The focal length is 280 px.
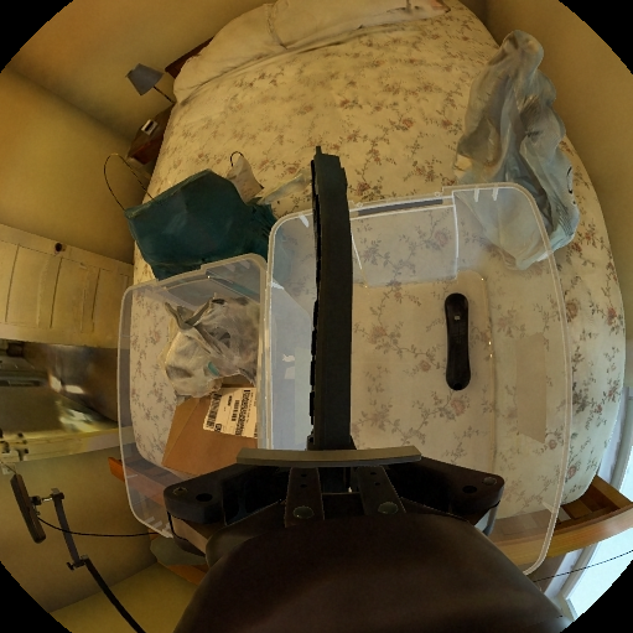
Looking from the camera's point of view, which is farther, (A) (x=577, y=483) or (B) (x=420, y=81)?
(B) (x=420, y=81)

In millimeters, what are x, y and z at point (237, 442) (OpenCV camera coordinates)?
(-154, 246, 483)

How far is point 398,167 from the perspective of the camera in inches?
23.71

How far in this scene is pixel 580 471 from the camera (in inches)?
13.47

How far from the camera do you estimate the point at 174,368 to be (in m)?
0.475

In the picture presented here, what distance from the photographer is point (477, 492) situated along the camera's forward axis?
73 mm

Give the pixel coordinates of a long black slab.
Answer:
(326,181)

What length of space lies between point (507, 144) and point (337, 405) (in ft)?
1.463

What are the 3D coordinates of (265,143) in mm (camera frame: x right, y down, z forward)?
(-164, -562, 760)

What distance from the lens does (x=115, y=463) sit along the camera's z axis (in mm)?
662

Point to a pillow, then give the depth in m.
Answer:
(197, 73), 0.895 m

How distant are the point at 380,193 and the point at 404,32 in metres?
0.818

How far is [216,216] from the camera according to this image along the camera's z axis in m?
0.412

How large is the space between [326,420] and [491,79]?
46.1 cm

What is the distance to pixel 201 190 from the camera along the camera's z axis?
38.3 cm

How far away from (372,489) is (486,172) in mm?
501

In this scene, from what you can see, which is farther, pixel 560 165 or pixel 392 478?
pixel 560 165

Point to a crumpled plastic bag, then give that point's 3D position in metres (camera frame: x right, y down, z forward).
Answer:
[232, 349], at (-0.148, 0.059, 0.465)

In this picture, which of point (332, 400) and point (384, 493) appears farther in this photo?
point (332, 400)

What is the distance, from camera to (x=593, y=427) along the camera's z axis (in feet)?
1.120
